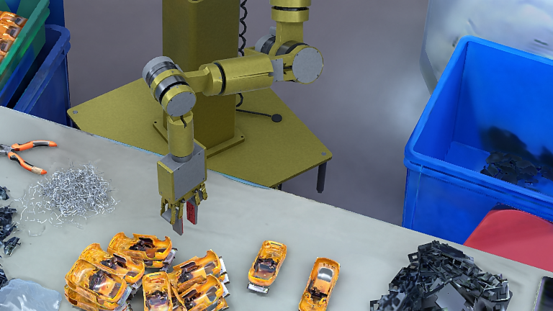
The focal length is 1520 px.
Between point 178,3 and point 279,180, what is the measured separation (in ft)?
1.828

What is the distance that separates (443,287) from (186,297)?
19.99 inches

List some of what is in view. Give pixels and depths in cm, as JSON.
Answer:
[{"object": "orange toy car shell", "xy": [136, 244], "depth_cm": 306.2}]

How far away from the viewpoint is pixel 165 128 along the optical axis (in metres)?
3.888

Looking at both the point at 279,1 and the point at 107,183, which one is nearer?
the point at 279,1

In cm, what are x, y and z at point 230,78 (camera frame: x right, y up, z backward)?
(-8.4, 14.2, -280.5)

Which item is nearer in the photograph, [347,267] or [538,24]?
[347,267]

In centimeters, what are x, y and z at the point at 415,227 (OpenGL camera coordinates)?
(36.7, -18.9, -400.4)

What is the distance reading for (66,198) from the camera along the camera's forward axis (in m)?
3.191

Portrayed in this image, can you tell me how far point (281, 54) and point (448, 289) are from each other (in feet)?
1.880

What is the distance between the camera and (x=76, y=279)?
116.89 inches

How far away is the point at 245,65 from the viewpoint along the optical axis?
111.24 inches

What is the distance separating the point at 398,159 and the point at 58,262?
56.83 inches

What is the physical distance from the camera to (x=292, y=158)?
3862mm

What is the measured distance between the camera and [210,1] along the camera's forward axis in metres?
3.485

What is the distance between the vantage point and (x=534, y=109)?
13.566ft

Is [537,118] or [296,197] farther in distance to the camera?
[537,118]

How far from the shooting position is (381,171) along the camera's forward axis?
13.895 feet
